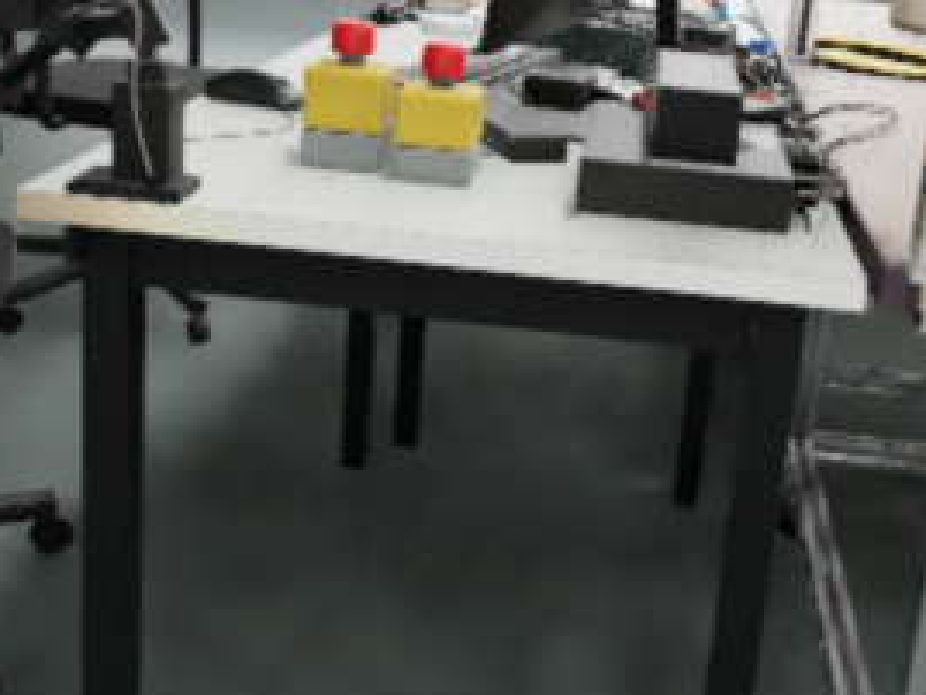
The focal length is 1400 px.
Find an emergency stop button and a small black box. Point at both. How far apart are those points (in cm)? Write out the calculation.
Emergency stop button: at (340, 108), depth ~ 125.5 cm
Small black box: at (703, 108), depth ~ 120.0 cm
Difference across the image ~ 32.3 cm
Depth difference = 125.5 - 120.0 = 5.5 cm
Straight-line distance = sqrt(difference across the image**2 + depth difference**2) = sqrt(32.3**2 + 5.5**2) = 32.8 cm
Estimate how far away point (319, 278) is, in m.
1.162
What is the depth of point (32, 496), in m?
1.940
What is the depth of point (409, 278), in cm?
115.8
